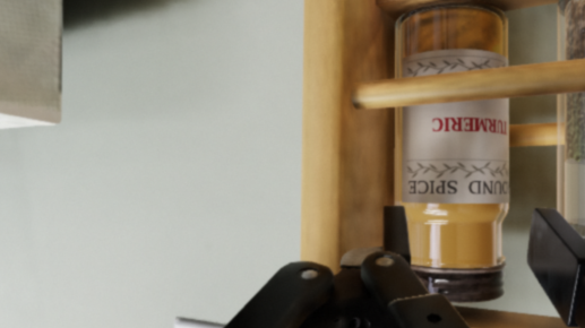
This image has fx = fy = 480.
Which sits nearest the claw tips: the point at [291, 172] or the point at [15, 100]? point at [291, 172]
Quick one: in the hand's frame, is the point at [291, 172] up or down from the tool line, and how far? 0.018 m down
